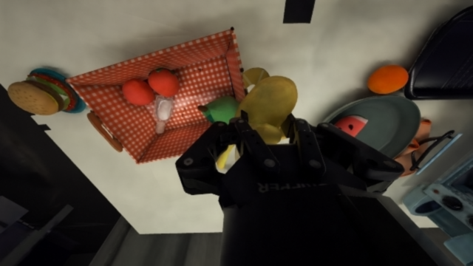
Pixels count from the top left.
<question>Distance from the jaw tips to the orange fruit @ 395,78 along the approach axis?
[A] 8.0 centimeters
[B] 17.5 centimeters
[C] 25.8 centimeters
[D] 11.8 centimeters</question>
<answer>D</answer>
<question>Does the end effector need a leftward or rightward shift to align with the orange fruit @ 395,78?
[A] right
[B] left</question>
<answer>A</answer>
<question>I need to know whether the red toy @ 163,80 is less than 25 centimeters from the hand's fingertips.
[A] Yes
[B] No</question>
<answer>A</answer>
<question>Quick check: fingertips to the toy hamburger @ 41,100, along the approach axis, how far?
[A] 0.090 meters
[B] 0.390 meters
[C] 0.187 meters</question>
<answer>A</answer>
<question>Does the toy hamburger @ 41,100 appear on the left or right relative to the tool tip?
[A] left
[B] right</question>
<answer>A</answer>
